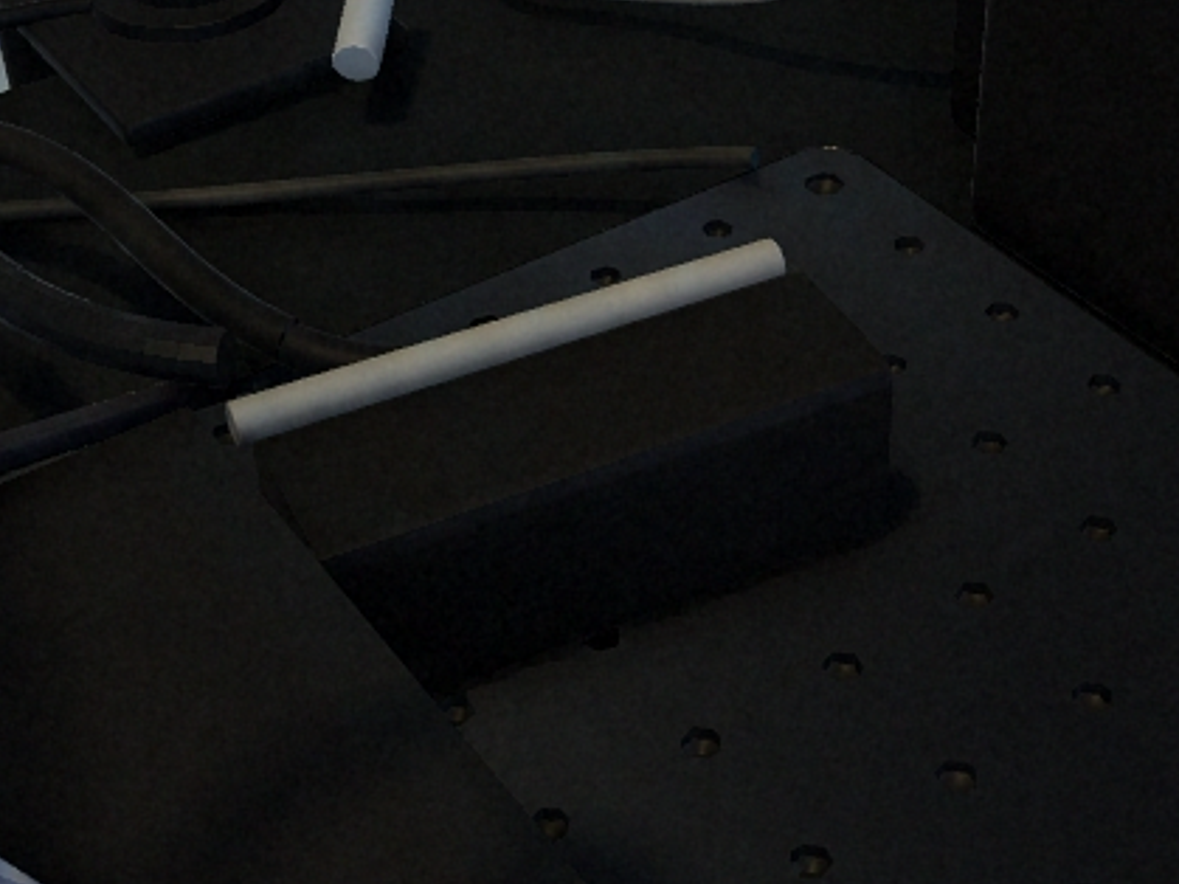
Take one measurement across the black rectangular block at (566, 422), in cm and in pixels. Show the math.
True size ≈ 4.8 cm
Endpoints: (533, 310), (627, 621)
Size in the image = √((627 − 533)² + (621 − 310)²) = 325 px
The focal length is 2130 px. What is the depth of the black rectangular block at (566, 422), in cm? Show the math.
Depth = focal length × true size / size in the image = 2130 × 4.8 / 325 = 31.5 cm
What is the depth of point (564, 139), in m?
0.450
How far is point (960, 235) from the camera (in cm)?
39.6
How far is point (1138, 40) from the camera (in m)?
0.355
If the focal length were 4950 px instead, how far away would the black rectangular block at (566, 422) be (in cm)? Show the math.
Depth = focal length × true size / size in the image = 4950 × 4.8 / 325 = 73.1 cm
